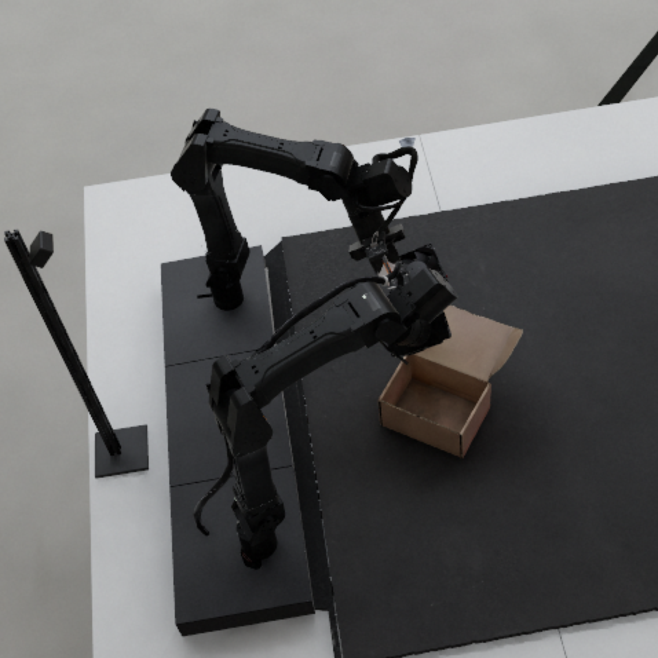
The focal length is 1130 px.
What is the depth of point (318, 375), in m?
2.236
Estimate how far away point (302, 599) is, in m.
1.907
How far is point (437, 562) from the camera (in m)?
1.986
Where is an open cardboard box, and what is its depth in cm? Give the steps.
Location: (464, 365)
Opposite edges: (417, 440), (473, 314)
Size in pixels = sqrt((473 - 417)**2 + (440 - 314)**2) = 138 px
Physical size ~ 26.5 cm
Depth = focal length * physical size / size in pixels = 1130 * 26.5 / 138 = 217.0 cm
